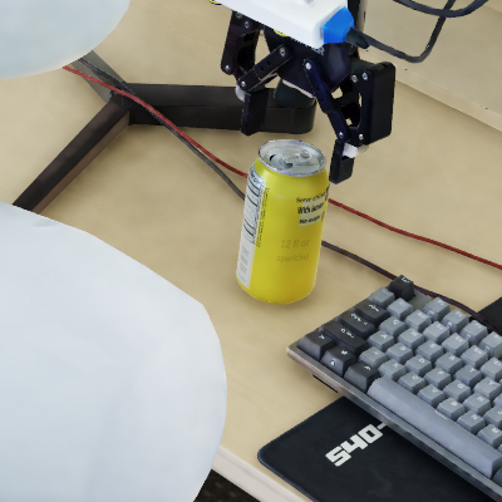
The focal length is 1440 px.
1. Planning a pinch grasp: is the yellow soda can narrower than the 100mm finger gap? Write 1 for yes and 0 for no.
1
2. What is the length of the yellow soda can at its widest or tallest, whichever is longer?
133mm
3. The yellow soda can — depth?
1146mm
